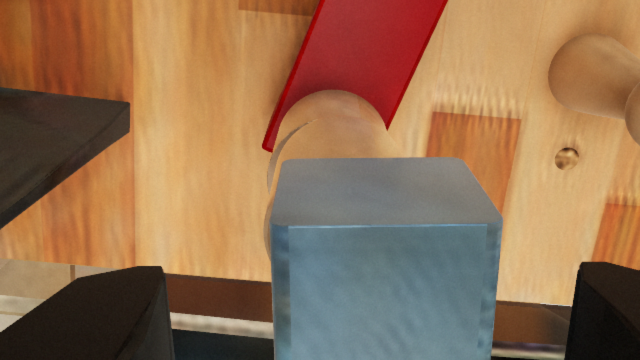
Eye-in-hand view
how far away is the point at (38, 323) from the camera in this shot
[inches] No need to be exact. approximately 3 inches
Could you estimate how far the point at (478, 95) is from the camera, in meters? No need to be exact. approximately 0.20 meters
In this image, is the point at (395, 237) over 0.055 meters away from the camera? yes
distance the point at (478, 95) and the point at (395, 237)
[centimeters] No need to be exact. approximately 13 centimeters
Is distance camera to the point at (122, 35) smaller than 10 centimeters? no
